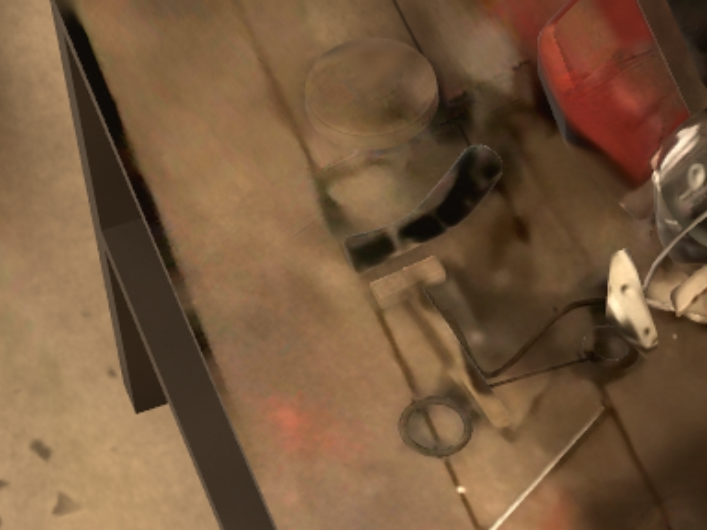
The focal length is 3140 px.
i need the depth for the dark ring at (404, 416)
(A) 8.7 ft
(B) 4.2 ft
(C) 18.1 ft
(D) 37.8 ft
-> (A) 8.7 ft
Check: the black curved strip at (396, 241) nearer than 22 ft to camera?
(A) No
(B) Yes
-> (B) Yes
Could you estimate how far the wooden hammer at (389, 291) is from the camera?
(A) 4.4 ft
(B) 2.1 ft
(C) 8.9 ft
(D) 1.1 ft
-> (C) 8.9 ft
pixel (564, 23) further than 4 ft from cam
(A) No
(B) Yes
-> (B) Yes
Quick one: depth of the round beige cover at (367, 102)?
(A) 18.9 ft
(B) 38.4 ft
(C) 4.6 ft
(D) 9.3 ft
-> (D) 9.3 ft
